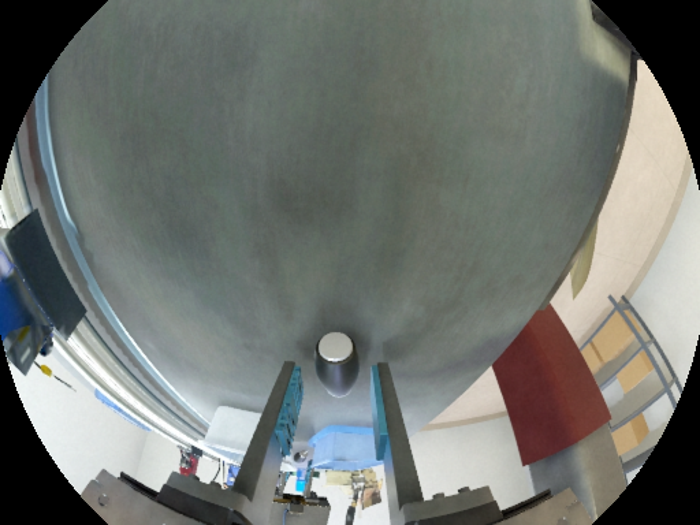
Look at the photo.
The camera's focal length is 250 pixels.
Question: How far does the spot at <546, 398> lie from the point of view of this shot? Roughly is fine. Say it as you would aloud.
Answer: Twenty-five centimetres

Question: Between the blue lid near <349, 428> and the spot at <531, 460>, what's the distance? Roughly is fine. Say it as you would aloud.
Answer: Thirty-three centimetres

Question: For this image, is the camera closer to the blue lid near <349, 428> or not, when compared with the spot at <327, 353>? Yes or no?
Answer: No

